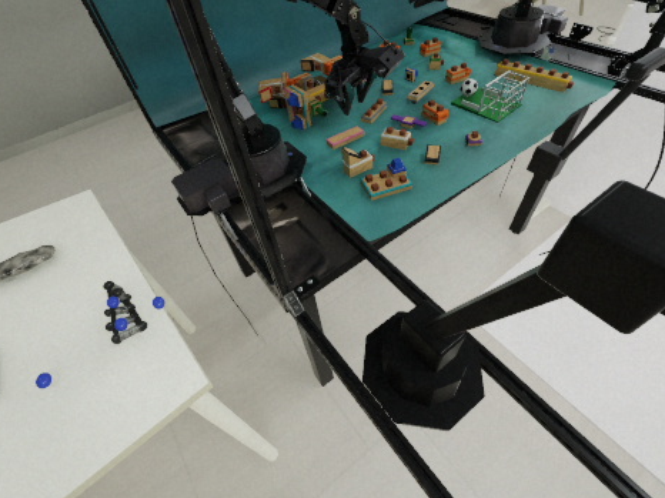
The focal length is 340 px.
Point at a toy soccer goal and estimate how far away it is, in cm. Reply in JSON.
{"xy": [477, 103], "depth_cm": 91.2}
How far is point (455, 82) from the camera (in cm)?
100.1
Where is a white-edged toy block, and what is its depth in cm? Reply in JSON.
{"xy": [400, 137], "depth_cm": 80.5}
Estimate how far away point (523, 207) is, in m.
1.433
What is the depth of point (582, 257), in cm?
16.6
